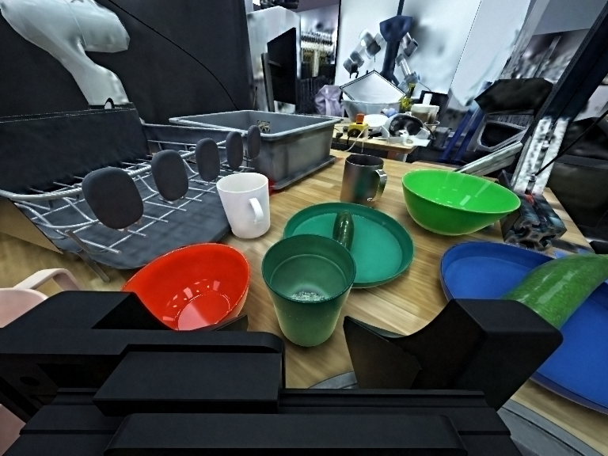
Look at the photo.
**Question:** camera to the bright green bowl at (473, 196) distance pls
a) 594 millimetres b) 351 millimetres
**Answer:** b)

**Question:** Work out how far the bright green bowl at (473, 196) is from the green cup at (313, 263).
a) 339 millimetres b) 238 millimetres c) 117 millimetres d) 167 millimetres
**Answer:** a)

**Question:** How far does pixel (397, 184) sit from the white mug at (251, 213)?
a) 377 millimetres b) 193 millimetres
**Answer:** a)

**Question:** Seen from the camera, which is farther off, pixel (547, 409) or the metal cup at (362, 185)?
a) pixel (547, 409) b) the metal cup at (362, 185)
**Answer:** b)

